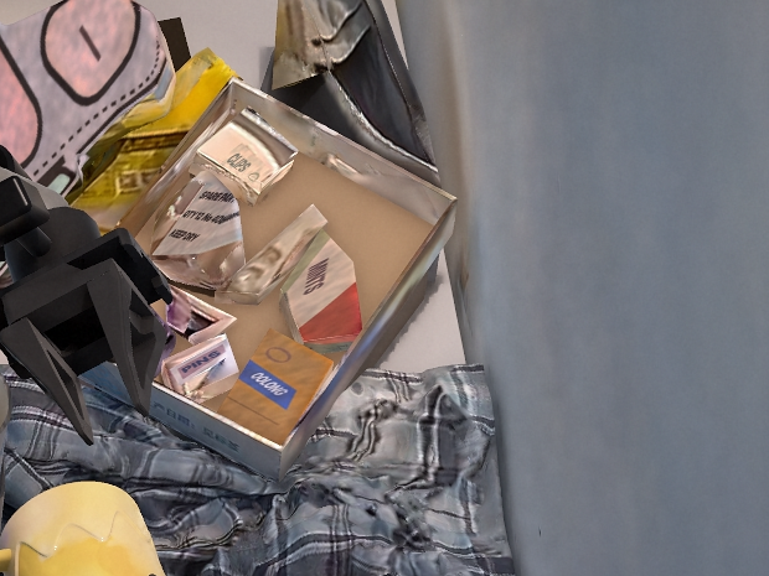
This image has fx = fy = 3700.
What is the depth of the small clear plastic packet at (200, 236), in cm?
253.9
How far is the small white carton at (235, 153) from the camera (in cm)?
252.9
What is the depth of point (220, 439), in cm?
241.4
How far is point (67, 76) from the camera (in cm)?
254.5
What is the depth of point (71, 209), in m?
2.143
